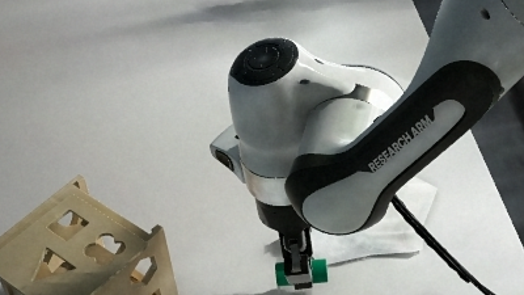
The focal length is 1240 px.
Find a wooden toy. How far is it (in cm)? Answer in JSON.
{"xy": [20, 261], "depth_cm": 136.2}
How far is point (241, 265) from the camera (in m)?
1.535
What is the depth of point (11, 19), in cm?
187.4
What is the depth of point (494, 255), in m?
1.531
